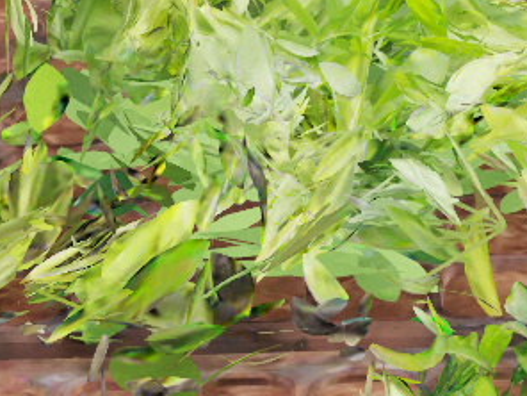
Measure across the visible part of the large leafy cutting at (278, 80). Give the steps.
Physical size ≈ 6.1 cm
Edges: (183, 54), (350, 101)
Size in the image = √((350 - 183)² + (101 - 54)²) = 173 px
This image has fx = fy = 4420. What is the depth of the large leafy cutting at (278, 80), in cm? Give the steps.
Distance from the camera = focal length · physical size / size in the image = 4420 · 6.1 / 173 = 155.8 cm
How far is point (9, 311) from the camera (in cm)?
154.2
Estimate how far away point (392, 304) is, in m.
1.536
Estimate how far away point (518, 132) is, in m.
1.554
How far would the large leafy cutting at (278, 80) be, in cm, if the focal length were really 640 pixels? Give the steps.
Distance from the camera = focal length · physical size / size in the image = 640 · 6.1 / 173 = 22.6 cm
